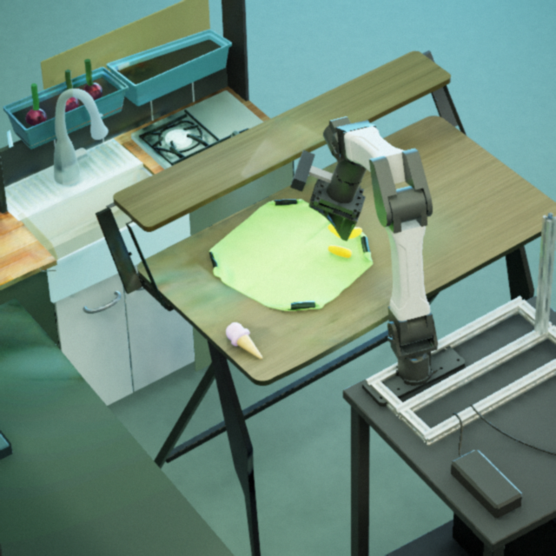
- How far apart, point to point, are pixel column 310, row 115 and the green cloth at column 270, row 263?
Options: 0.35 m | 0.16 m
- 0.35 m
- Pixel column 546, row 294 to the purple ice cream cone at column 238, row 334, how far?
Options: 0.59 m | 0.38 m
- 0.59 m
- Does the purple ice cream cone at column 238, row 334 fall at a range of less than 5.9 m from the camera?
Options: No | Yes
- Yes
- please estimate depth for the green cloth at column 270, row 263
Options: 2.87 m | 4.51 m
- 4.51 m
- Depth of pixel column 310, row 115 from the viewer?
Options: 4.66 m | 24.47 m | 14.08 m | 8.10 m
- 4.66 m
